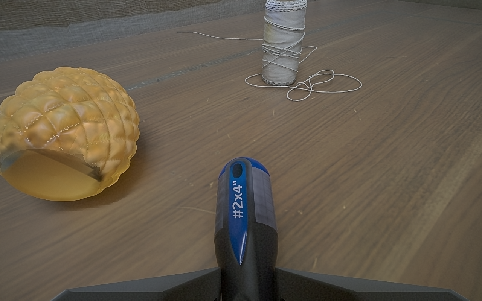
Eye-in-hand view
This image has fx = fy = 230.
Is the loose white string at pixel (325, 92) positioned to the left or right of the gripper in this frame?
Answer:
right
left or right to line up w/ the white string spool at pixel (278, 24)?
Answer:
right
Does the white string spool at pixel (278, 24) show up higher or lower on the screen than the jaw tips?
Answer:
higher
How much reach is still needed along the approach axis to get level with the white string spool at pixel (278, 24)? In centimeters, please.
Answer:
15.7
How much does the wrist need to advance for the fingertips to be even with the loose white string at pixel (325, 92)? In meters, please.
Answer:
0.194
